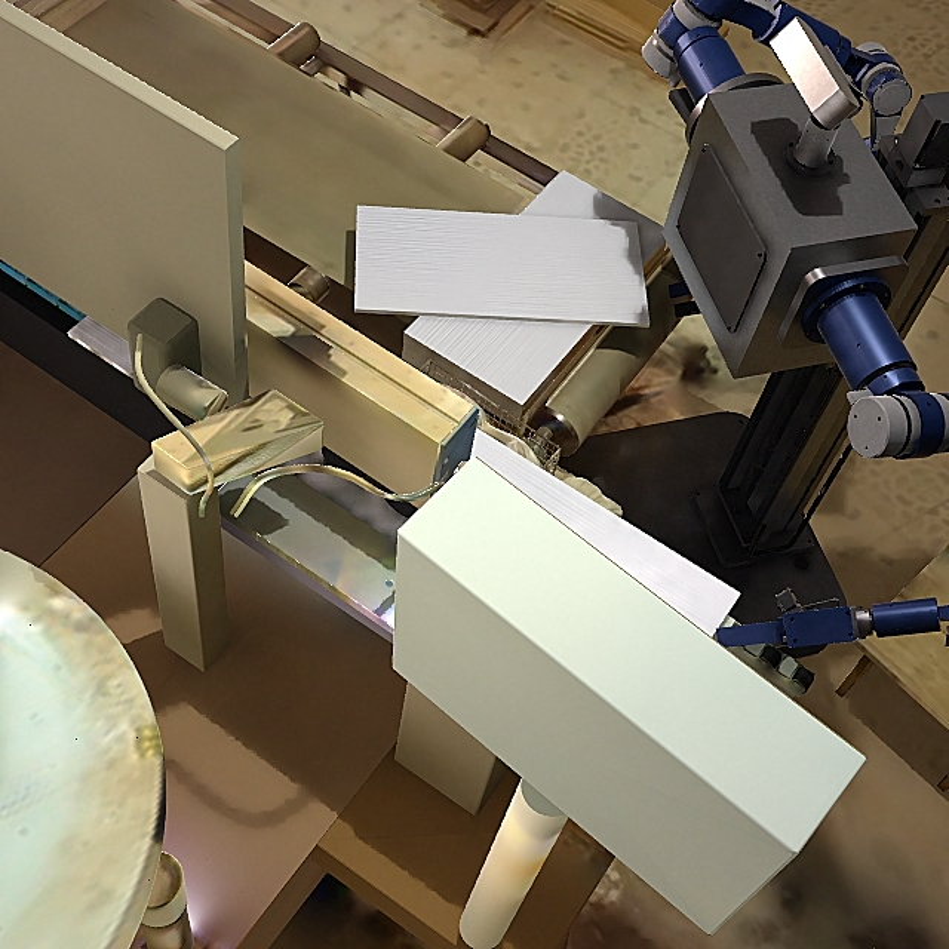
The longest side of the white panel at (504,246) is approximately 50 cm.
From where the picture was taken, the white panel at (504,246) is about 240 cm away.
